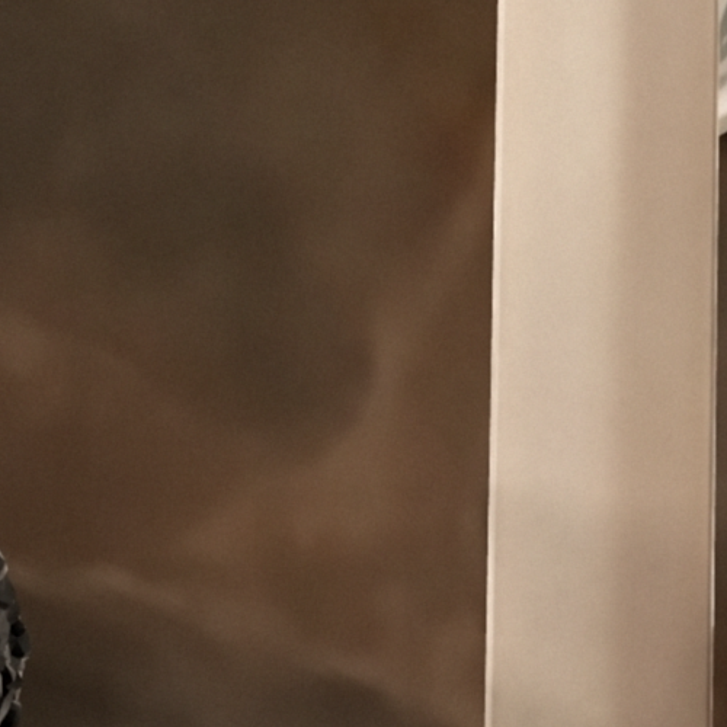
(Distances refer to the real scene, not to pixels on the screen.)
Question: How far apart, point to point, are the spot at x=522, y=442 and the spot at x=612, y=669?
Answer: 19 mm

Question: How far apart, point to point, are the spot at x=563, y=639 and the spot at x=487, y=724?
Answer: 9 mm

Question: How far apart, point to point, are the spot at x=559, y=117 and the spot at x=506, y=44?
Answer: 7 mm

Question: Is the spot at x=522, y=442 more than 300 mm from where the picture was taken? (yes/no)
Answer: no

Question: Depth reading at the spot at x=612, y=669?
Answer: 112 mm

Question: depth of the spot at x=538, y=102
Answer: 113 mm

